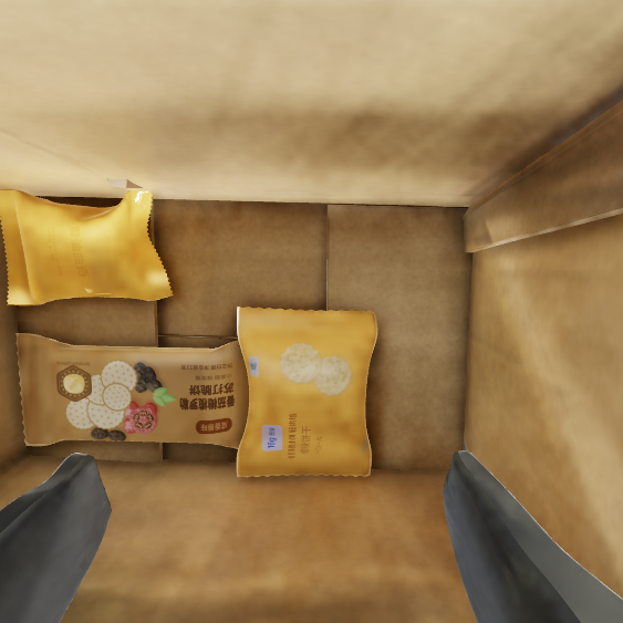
- TCP-closest the brown biscuit packet @ column 69, row 383 or the point at column 175, row 69: The point at column 175, row 69
- gripper lateral delta to the yellow snack packet @ column 319, row 351: Right by 1 centimetre
- lens-to-yellow snack packet @ column 319, row 351 distance: 19 centimetres
- shift to point the jaws at the point at column 329, row 13: Right by 1 centimetre; up by 10 centimetres
